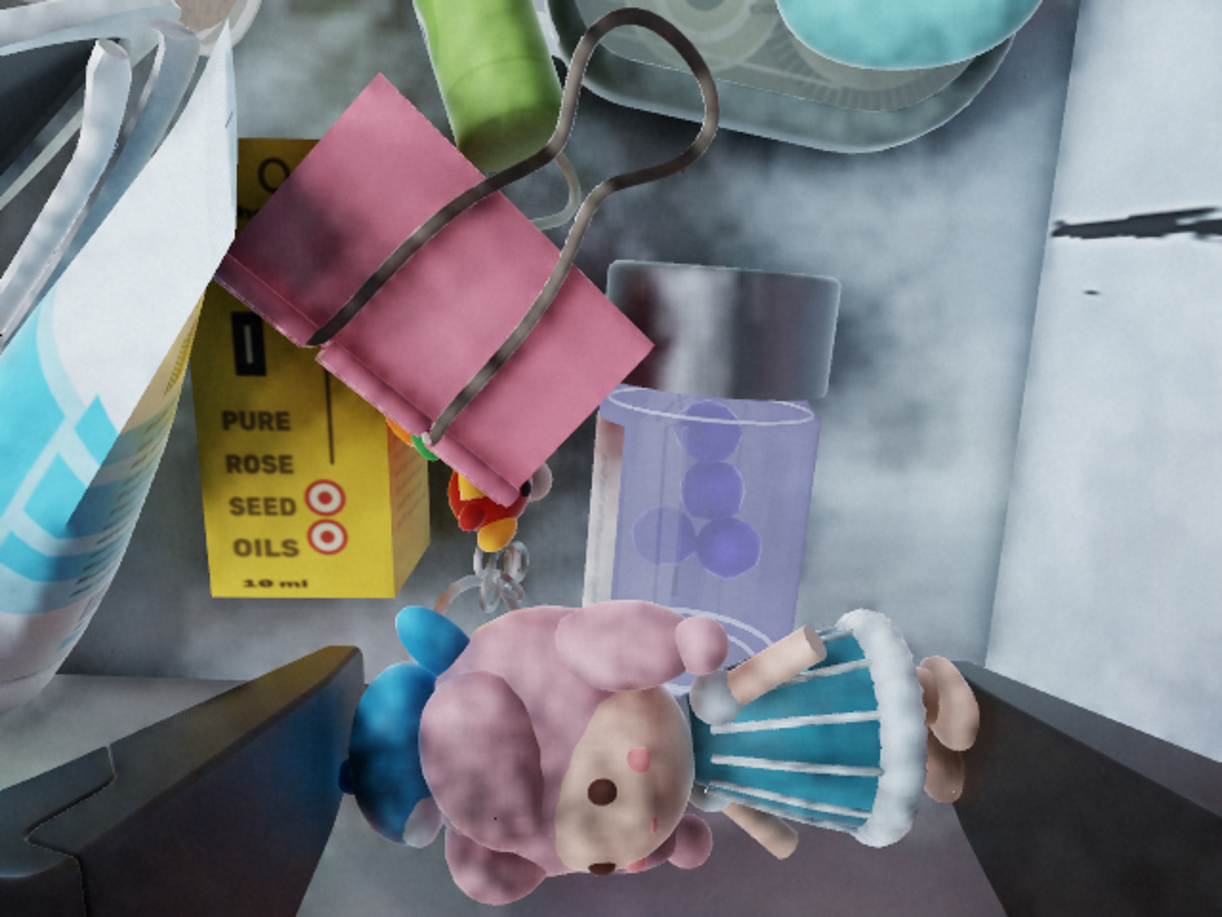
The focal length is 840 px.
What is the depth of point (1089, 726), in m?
0.083
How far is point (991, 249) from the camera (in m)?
0.157
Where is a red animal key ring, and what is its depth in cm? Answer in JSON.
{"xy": [476, 511], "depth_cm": 13.5}
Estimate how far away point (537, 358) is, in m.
0.118
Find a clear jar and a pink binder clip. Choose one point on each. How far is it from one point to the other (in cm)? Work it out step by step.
Clear jar: at (757, 360), depth ~ 12.4 cm
Pink binder clip: at (346, 226), depth ~ 10.7 cm
Difference across the image ~ 5.7 cm
Depth difference = 12.4 - 10.7 = 1.7 cm
Straight-line distance = sqrt(difference across the image**2 + depth difference**2) = sqrt(5.7**2 + 1.7**2) = 5.9 cm
